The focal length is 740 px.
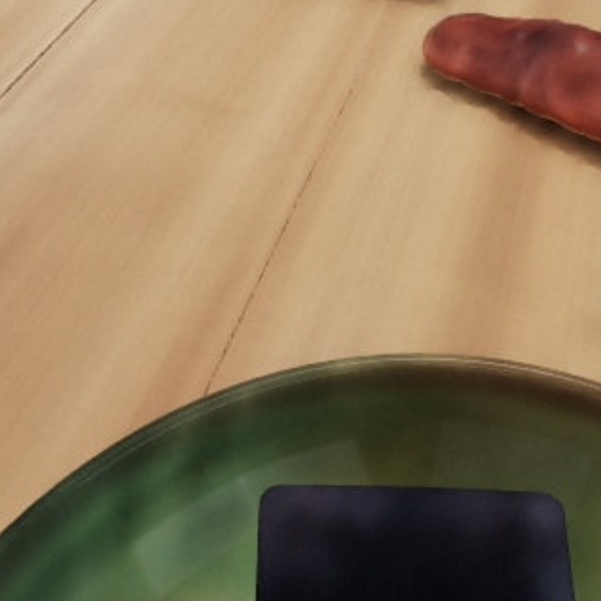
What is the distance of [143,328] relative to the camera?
0.862 feet

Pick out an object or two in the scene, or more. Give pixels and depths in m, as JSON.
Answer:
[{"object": "red pepper", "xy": [471, 52], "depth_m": 0.322}]

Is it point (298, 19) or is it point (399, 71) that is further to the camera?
point (298, 19)

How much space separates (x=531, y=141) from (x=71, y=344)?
20.0 centimetres

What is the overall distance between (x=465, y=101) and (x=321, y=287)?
0.413 ft

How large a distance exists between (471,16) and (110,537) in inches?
10.75

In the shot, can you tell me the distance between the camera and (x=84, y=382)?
250mm

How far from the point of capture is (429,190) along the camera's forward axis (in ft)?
0.969

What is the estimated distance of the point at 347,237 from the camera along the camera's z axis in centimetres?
28.2

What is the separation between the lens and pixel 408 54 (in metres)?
0.360

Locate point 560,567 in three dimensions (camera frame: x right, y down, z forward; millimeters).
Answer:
(48, 49, 127)

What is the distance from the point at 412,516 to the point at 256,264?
15.5 cm

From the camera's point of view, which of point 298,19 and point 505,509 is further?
point 298,19

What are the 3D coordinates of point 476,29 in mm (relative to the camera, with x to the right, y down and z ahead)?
(79, -117, 323)

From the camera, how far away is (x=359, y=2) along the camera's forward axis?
39.5cm

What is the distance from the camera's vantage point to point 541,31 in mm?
308

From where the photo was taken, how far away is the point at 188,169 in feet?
1.042
